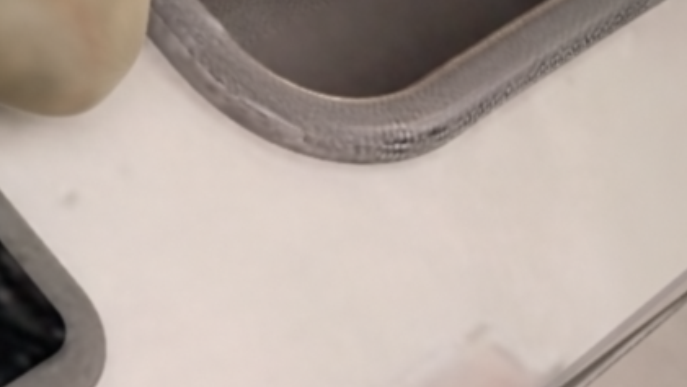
1. Say which is nearer to the lens: the spot at (266,280) or the spot at (509,25).
the spot at (266,280)
2. Find the depth of the spot at (204,113).
0.399m
3. Which of the spot at (519,157) and the spot at (221,376) is the camera farther from?
the spot at (519,157)
4. How far does the camera sit from the spot at (22,137)?
0.376m
5. How far is the spot at (364,118) from me, looking through this camera?
0.408m
6. For the log: distance between the spot at (204,113) and the spot at (266,280)?
0.034m
7. How far is the spot at (509,25) to the spot at (22,137)?
0.113m
